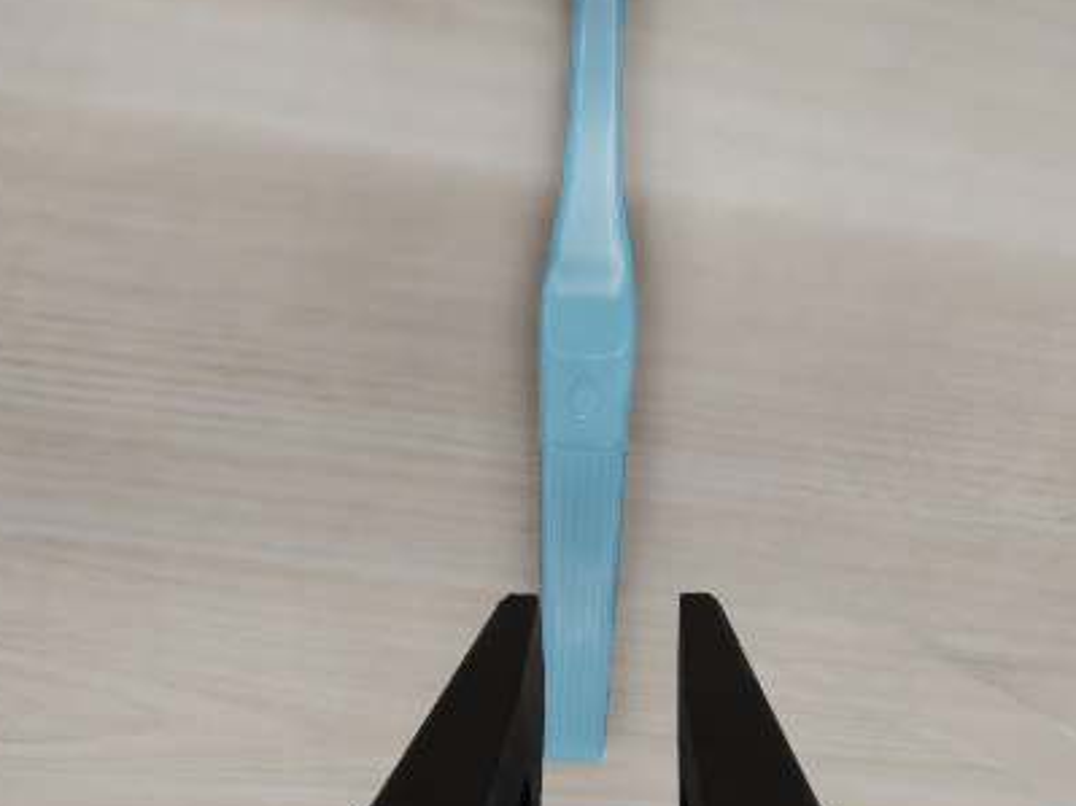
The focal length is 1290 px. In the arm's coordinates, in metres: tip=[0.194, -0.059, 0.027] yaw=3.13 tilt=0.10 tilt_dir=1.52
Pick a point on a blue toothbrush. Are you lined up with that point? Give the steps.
Blue toothbrush: at (583, 311)
Going straight down, the gripper lands at: (622, 288)
Error right in the picture ≈ -0.005 m
Error up in the picture ≈ -0.003 m
Picture right, in the arm's axes = (cos(yaw), sin(yaw)) = (cos(3.13), sin(3.13)) = (-1.000, 0.012)
Picture up, in the arm's axes = (-sin(yaw), cos(yaw)) = (-0.012, -1.000)
Move = error right × picture right + error up × picture up = -0.005 × (-1.000, 0.012) + (-0.003) × (-0.012, -1.000) = (0.005, 0.003) m
Target = tip + move = (0.194, -0.059) + (0.005, 0.003) = (0.199, -0.056) m
Distance to move = √(0.005² + 0.003²) = 0.006 m
Lined up (within 0.02 m)? 0.006 < 0.02, so yes
